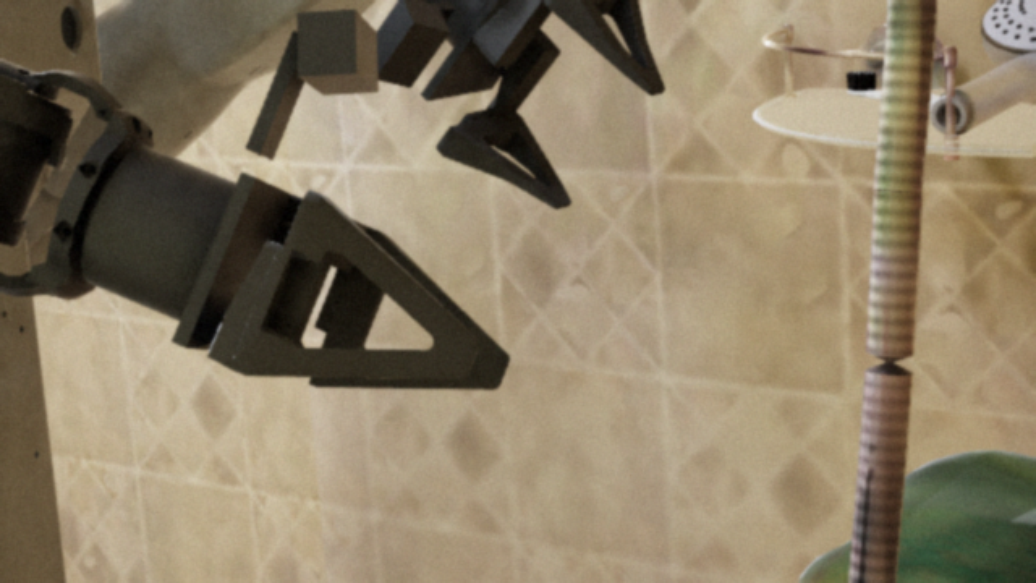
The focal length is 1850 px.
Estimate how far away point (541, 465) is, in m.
1.458
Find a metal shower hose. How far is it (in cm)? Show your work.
Location: (905, 144)
Opposite edges: (869, 289), (917, 293)
Span in the image = √((917 - 869)² + (293 - 289)²) = 48 px
Real span ≈ 1.3 cm
Depth = focal length · real span / span in the image = 1850 · 1.3 / 48 = 50.1 cm
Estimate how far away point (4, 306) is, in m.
1.066
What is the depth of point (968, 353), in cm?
122.1
